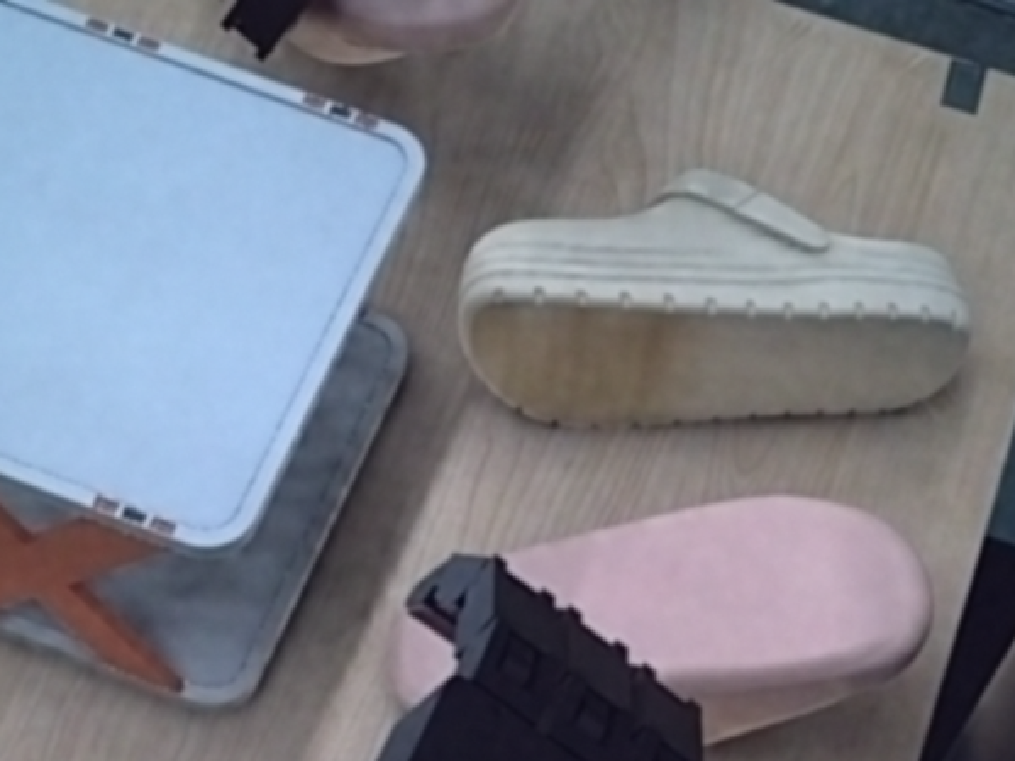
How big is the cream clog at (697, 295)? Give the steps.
True span ≈ 25.4 cm
Endpoints: (459, 310), (958, 280)
Apparent span = √((958 - 459)² + (310 - 280)²) = 500 px
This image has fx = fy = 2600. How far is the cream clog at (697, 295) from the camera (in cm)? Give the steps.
Depth = focal length · true span / apparent span = 2600 · 25.4 / 500 = 132.1 cm
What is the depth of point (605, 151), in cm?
142.7
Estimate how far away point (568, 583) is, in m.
1.24
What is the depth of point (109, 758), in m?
1.25
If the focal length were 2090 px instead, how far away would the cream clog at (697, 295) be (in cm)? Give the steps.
Depth = focal length · true span / apparent span = 2090 · 25.4 / 500 = 106.2 cm
